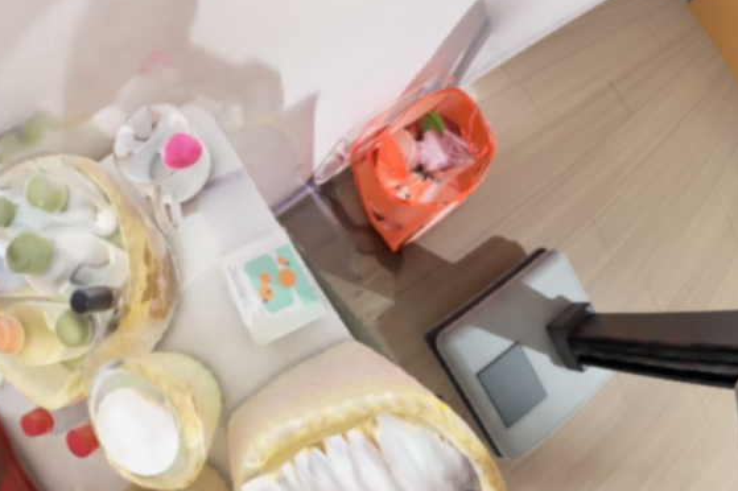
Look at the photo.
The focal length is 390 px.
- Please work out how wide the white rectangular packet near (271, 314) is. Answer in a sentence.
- Edge to edge, the white rectangular packet near (271, 314) spans 5.5 cm.
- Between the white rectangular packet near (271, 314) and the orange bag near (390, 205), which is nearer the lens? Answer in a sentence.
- When the orange bag near (390, 205) and the white rectangular packet near (271, 314) are compared by distance to the camera, the closer is the white rectangular packet.
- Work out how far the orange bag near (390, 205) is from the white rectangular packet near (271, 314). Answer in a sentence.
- A straight line from the orange bag near (390, 205) to the white rectangular packet near (271, 314) would be 74.2 cm long.
